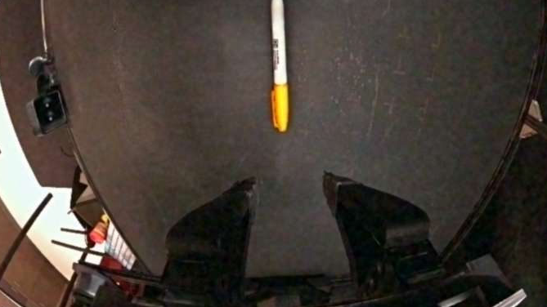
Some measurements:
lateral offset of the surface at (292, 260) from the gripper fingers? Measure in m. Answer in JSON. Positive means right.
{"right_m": 0.019}
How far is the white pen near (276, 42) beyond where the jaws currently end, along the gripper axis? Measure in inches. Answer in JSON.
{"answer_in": 3.8}
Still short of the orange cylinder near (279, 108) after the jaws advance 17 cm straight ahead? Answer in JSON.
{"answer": false}
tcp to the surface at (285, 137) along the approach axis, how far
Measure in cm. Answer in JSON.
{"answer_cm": 11.3}
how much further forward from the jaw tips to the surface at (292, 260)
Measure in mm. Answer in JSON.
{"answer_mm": 125}
